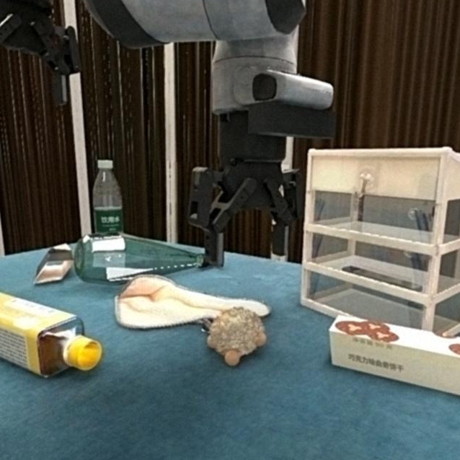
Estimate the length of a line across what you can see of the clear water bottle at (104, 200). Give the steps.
Physical size: about 6.2 cm
Endpoints: (93, 201), (121, 200)
Size in the image = sqrt((121 - 93)^2 + (201 - 200)^2) = 28 px
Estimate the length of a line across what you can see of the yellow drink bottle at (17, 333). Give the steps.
Physical size: about 7.4 cm
Endpoints: (9, 361), (28, 301)
Size in the image = sqrt((28 - 9)^2 + (361 - 301)^2) = 63 px
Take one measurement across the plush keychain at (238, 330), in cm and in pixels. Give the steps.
Physical size: about 6.9 cm
Endpoints: (214, 348), (260, 315)
Size in the image = sqrt((260 - 214)^2 + (348 - 315)^2) = 57 px
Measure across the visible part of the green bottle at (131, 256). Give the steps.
Physical size: about 22.0 cm
Endpoints: (73, 262), (188, 251)
Size in the image = sqrt((188 - 73)^2 + (262 - 251)^2) = 116 px
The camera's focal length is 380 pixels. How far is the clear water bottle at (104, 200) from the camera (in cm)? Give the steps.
Depth = focal length * physical size / size in the image = 380 * 6.2 / 28 = 84.1 cm
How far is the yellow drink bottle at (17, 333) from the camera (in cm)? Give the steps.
Depth = focal length * physical size / size in the image = 380 * 7.4 / 63 = 44.6 cm
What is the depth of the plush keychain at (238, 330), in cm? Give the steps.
Depth = focal length * physical size / size in the image = 380 * 6.9 / 57 = 46.0 cm
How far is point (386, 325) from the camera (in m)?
0.441
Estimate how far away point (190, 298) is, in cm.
62.2
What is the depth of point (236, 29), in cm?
30.0
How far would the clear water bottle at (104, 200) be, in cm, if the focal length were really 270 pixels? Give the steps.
Depth = focal length * physical size / size in the image = 270 * 6.2 / 28 = 59.8 cm
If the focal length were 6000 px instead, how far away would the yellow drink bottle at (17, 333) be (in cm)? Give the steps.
Depth = focal length * physical size / size in the image = 6000 * 7.4 / 63 = 704.8 cm
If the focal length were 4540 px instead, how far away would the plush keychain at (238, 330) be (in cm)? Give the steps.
Depth = focal length * physical size / size in the image = 4540 * 6.9 / 57 = 549.6 cm
